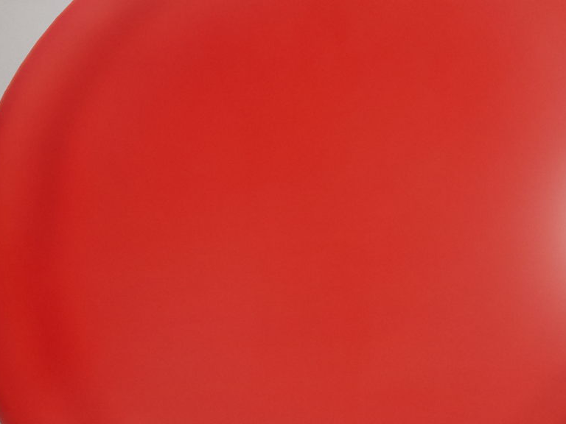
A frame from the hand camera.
<question>Tell me if the surface at (240,28) is beyond 4.1in from the camera.</question>
<answer>no</answer>
<question>Tell me if the surface at (125,104) is beyond 5in from the camera.</question>
<answer>no</answer>
<question>Tell me if the surface at (134,366) is beyond 1in from the camera.</question>
<answer>yes</answer>
<question>Tell me if the surface at (253,122) is beyond 4.4in from the camera.</question>
<answer>no</answer>
<question>Tell me if the surface at (343,364) is beyond 1in from the camera.</question>
<answer>yes</answer>
<question>Tell me if the surface at (194,396) is beyond 1.4in from the camera.</question>
<answer>yes</answer>
